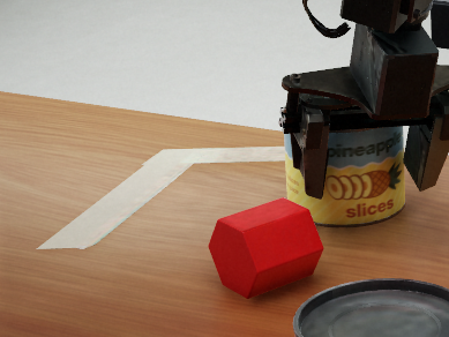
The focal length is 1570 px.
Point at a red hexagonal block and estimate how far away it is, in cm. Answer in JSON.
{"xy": [275, 244], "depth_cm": 76.3}
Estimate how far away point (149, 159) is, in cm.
95.6
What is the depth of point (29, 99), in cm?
107.7
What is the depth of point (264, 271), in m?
0.76
